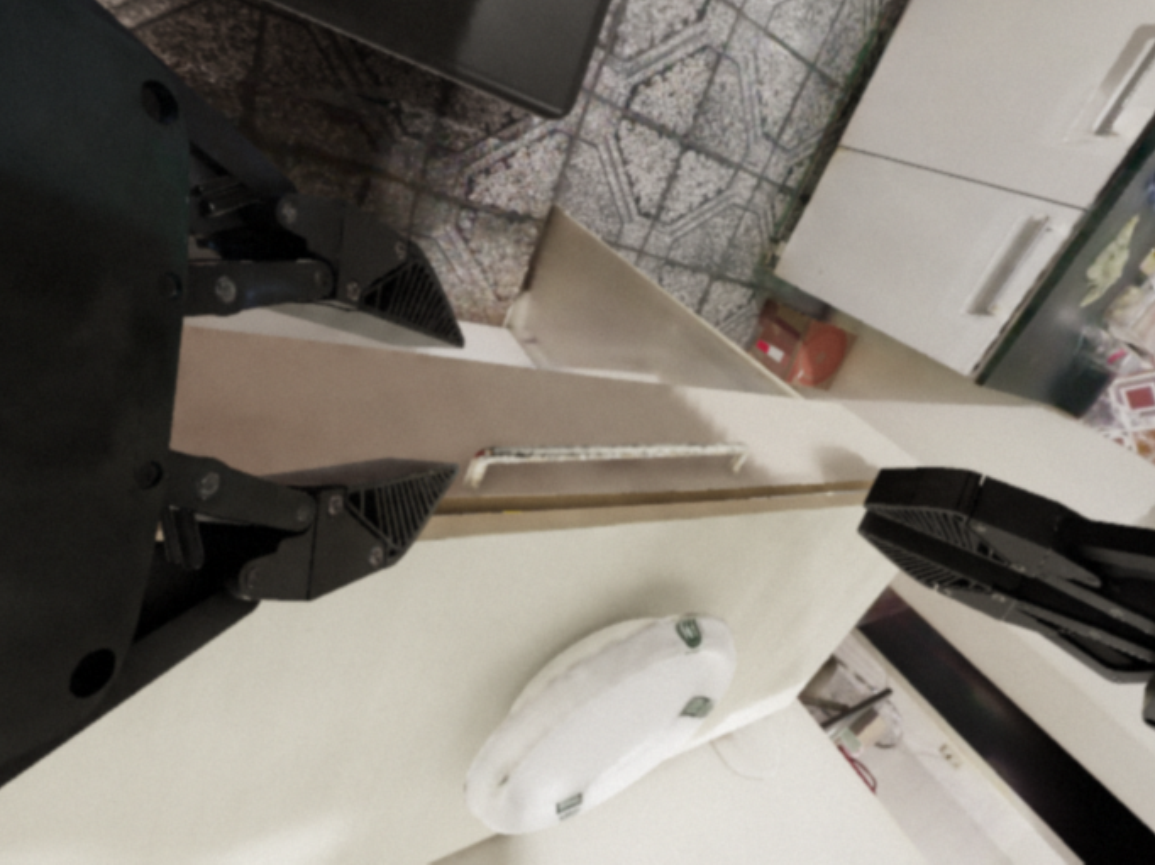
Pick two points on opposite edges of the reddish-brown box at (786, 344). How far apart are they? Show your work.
True size ≈ 33.3 cm
Opposite edges: (755, 332), (841, 367)
Apparent size = √((841 − 755)² + (367 − 332)²) = 93 px
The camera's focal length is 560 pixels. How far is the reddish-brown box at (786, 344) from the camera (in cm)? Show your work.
Depth = focal length × true size ÷ apparent size = 560 × 33.3 ÷ 93 = 200.5 cm
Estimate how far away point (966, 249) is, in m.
1.287
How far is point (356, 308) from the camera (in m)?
0.135
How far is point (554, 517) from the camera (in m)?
0.305
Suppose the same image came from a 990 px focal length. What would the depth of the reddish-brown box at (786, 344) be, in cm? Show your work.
Depth = focal length × true size ÷ apparent size = 990 × 33.3 ÷ 93 = 354.5 cm
